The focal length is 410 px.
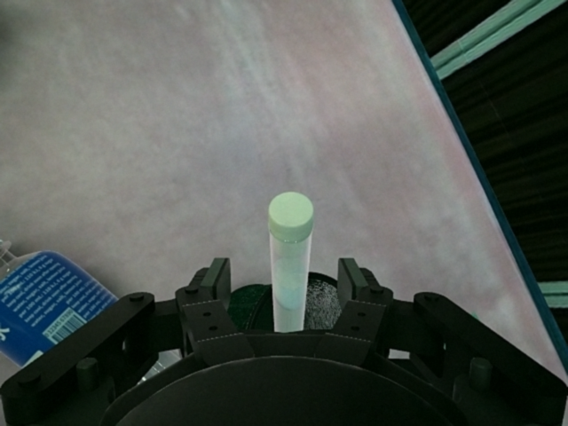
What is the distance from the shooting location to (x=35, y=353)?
0.23 metres

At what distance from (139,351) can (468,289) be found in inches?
15.91

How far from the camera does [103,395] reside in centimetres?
10.5

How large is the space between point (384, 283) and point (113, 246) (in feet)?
0.84

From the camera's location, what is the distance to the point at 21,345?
0.23 m

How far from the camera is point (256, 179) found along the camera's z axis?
374mm

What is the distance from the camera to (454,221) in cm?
46.3

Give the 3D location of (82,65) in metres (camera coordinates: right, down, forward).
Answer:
(-0.164, -0.120, 0.330)

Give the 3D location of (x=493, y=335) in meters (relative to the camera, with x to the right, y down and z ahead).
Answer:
(0.062, 0.036, 0.120)

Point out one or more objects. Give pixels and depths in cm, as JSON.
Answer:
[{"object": "clear capped tube", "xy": [295, 272], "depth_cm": 20.4}]

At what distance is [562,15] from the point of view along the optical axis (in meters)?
0.60

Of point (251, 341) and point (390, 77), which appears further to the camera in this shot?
point (390, 77)

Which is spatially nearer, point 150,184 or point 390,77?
point 150,184

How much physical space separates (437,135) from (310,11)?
0.20 metres

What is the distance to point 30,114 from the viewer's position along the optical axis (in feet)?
1.00

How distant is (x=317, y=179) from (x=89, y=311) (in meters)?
0.24

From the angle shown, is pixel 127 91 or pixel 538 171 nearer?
pixel 127 91

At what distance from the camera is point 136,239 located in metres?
0.32
